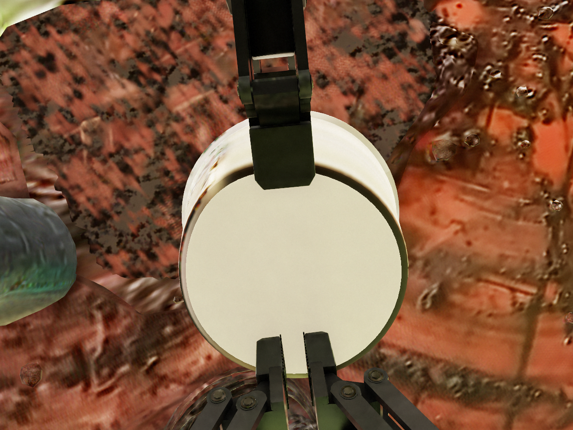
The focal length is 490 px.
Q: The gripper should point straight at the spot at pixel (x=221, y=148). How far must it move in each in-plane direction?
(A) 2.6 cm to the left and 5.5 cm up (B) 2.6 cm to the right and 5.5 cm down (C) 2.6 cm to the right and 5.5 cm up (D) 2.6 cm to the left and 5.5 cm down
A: A
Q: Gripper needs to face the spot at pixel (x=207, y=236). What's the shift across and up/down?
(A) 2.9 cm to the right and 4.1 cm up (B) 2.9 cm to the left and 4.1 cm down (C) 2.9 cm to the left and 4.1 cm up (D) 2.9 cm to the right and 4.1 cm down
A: C
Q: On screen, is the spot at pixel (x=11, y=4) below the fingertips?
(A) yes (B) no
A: B
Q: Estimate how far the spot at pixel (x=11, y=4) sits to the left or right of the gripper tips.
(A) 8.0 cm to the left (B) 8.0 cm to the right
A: A
